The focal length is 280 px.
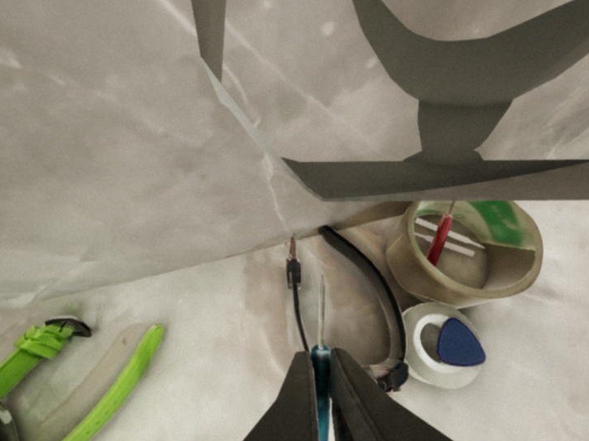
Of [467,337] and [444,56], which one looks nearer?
[444,56]

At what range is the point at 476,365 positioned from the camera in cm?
17.5

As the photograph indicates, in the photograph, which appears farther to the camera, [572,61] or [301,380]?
[301,380]

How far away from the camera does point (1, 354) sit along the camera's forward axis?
0.205 m

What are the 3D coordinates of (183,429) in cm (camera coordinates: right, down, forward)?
(-7.3, 13.9, 18.2)

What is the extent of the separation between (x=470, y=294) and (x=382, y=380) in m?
0.073

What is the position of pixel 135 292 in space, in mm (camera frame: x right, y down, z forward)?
(-128, 58, 221)

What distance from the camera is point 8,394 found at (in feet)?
0.637

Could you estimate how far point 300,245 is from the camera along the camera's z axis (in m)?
0.233

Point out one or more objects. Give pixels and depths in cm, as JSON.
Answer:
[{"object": "black watch", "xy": [399, 371], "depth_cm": 15.8}, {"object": "red mini screwdriver", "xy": [440, 244], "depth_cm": 20.2}, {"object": "blue triangular pick", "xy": [450, 348], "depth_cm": 17.9}, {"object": "packing tape roll", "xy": [514, 225], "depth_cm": 19.3}]

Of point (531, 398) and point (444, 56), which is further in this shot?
point (531, 398)

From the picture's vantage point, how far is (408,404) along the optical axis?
0.184 meters

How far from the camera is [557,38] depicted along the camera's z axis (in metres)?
0.013

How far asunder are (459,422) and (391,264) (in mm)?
107

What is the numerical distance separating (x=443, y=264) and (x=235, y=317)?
0.556 feet

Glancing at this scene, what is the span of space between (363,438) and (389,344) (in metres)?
0.161

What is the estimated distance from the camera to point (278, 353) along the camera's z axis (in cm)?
19.9

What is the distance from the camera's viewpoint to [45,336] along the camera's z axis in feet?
0.634
